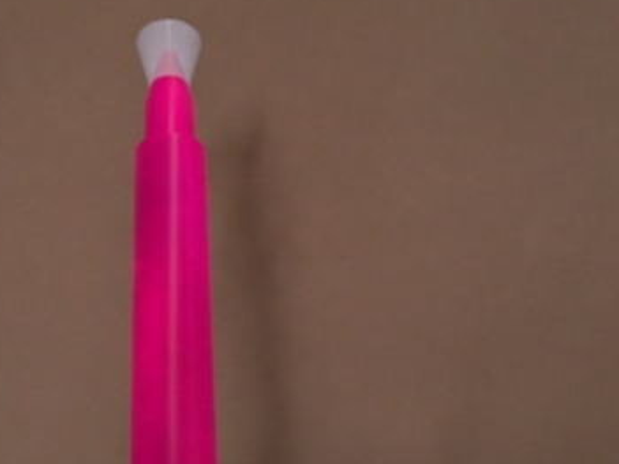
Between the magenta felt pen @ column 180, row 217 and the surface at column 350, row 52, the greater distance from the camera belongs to the surface at column 350, row 52.
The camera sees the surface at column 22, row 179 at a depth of 10.5 inches.
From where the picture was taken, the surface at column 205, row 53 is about 11.4 inches away.
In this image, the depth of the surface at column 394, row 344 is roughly 9.9 inches.
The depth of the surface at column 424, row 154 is 10.9 inches.
